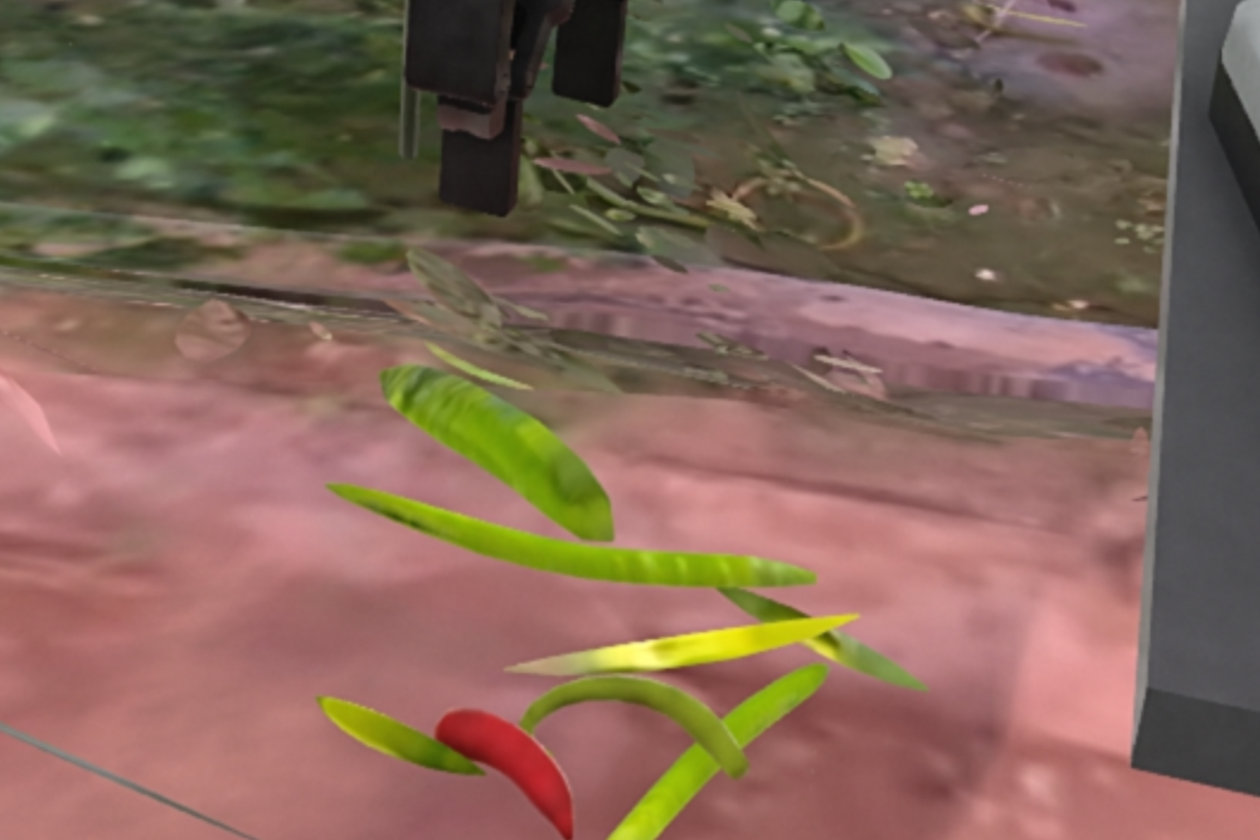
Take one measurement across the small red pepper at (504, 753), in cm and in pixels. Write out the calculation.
True span ≈ 5.6 cm
Edge pixels: (448, 710), (572, 806)
Apparent span = √((572 − 448)² + (806 − 710)²) = 157 px
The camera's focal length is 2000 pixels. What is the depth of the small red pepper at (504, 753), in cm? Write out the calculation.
Depth = focal length × true span ÷ apparent span = 2000 × 5.6 ÷ 157 = 71.3 cm
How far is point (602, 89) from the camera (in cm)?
65.9
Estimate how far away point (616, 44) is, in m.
0.65
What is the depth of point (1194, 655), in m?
0.23
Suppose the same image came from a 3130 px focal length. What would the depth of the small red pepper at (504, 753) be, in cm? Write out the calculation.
Depth = focal length × true span ÷ apparent span = 3130 × 5.6 ÷ 157 = 111.6 cm
